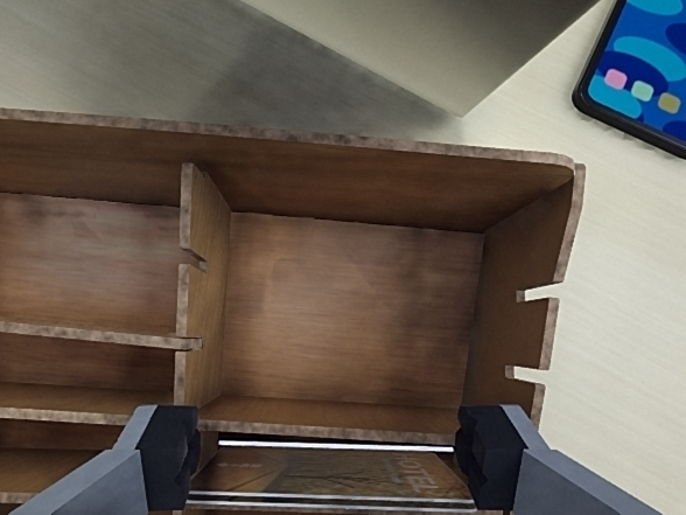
Give the end-effector-frame move to the card at 293,466, all three parts. In centimetres, please. left 1.1 centimeters, down 3.7 centimeters, forward 2.3 centimeters
If we only count the gripper's forward direction, how far is the spot at 14,412 from the fingertips in centimetres? 0.8 centimeters
Tell me the up/down offset of the spot at 141,89 relative to the end effector's line of sight in the wrist image. In centimetres, please. up 9.3 centimeters
